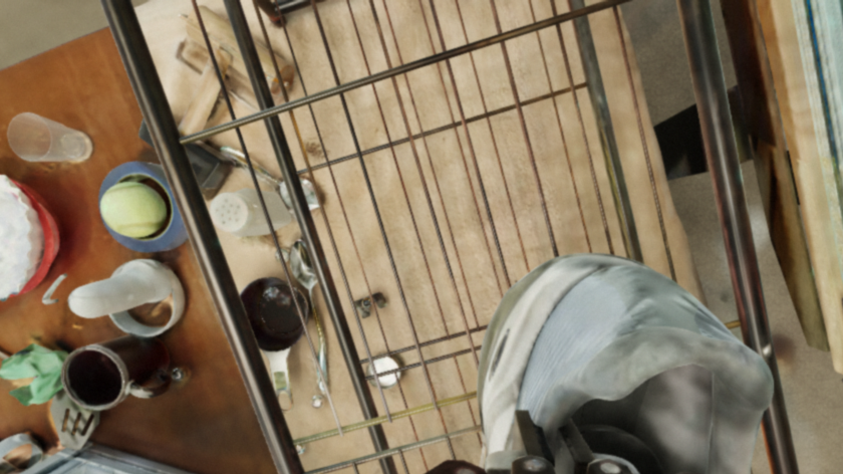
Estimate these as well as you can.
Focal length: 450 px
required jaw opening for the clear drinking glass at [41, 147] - 4.9 centimeters
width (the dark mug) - 7.2 centimeters
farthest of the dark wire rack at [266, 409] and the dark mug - the dark mug
